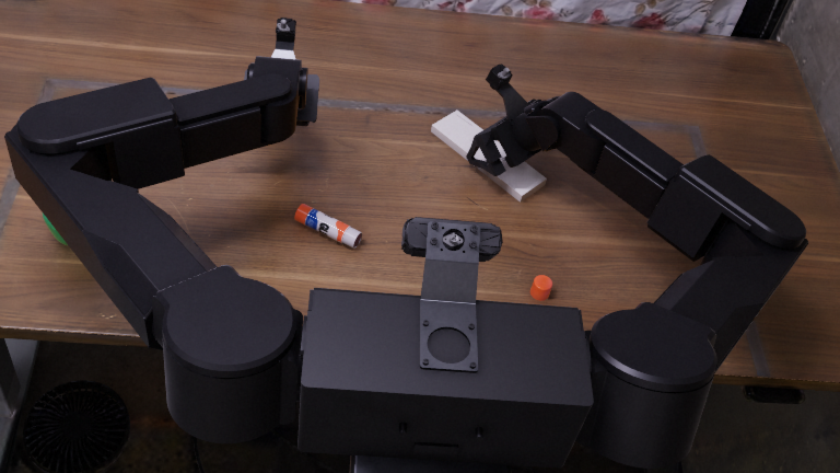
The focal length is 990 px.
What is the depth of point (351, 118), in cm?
156.7
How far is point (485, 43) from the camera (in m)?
1.732
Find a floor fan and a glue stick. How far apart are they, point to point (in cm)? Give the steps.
Floor fan: at (53, 448), depth ≈ 201.8 cm
Glue stick: at (340, 229), depth ≈ 138.1 cm
Difference across the image ≈ 77.3 cm
Depth difference = 201.8 - 138.1 = 63.7 cm
Distance = √(difference across the image² + depth difference²) = √(77.3² + 63.7²) = 100.2 cm
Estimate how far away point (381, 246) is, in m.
1.402
